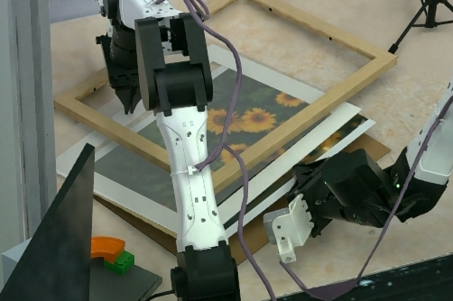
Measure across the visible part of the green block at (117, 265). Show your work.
Actual size: about 4.1 cm
Endpoints: (109, 270), (134, 257)
Size in the image = sqrt((134 - 109)^2 + (270 - 257)^2) = 28 px
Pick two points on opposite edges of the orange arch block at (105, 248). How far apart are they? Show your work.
Actual size: about 3.4 cm
Endpoints: (103, 259), (109, 237)
Size in the image = sqrt((109 - 103)^2 + (259 - 237)^2) = 23 px
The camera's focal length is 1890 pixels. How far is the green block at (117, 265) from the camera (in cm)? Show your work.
Distance from the camera = focal length * actual size / size in the image = 1890 * 4.1 / 28 = 276.7 cm
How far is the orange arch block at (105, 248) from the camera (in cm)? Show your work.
Distance from the camera = focal length * actual size / size in the image = 1890 * 3.4 / 23 = 279.4 cm
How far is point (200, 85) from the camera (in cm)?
257.6
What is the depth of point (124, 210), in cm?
281.8
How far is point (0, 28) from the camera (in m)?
1.874
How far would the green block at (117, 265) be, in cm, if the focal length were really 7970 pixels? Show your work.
Distance from the camera = focal length * actual size / size in the image = 7970 * 4.1 / 28 = 1167.0 cm
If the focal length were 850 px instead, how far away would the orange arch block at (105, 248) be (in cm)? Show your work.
Distance from the camera = focal length * actual size / size in the image = 850 * 3.4 / 23 = 125.7 cm
